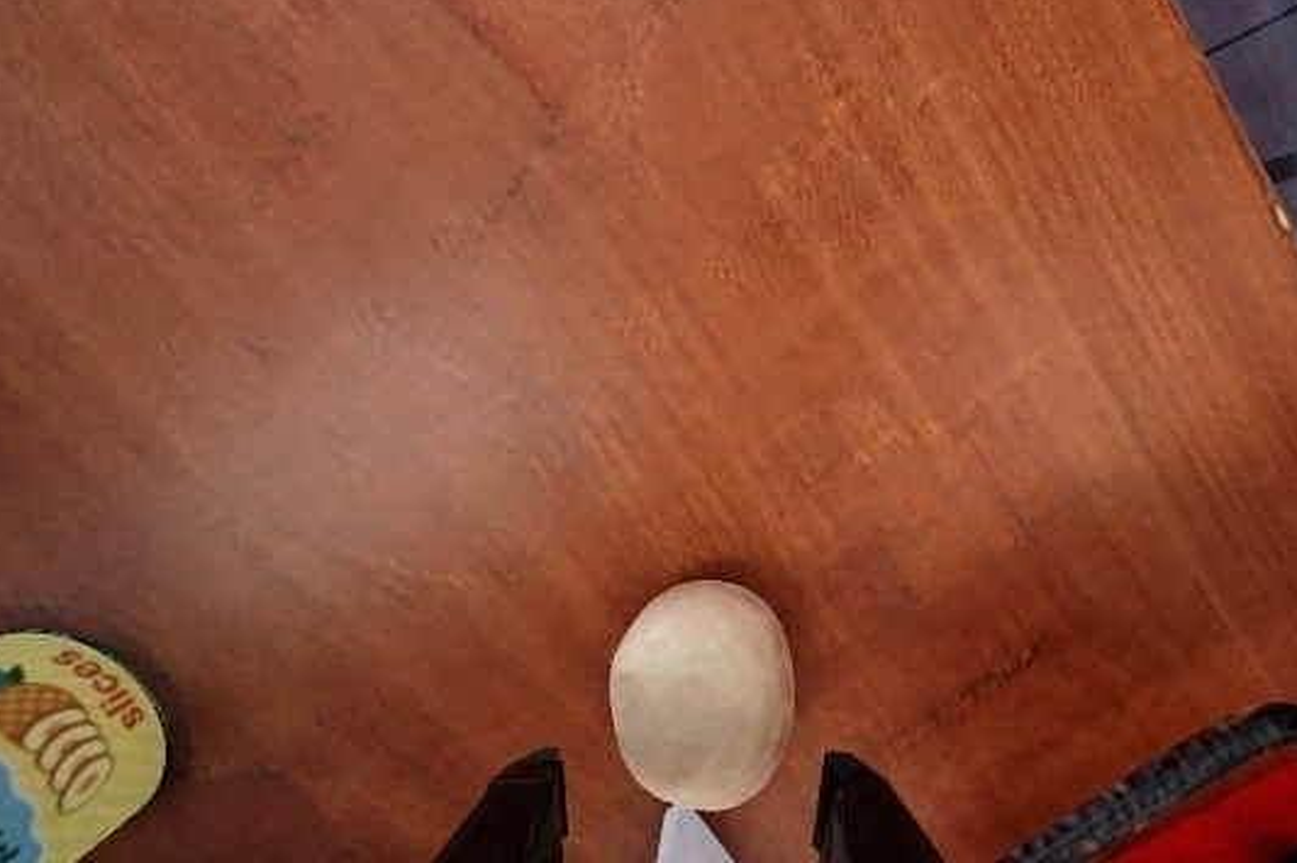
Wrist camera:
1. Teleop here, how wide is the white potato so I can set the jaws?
4.3 centimeters
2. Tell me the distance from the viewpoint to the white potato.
12.2 centimeters
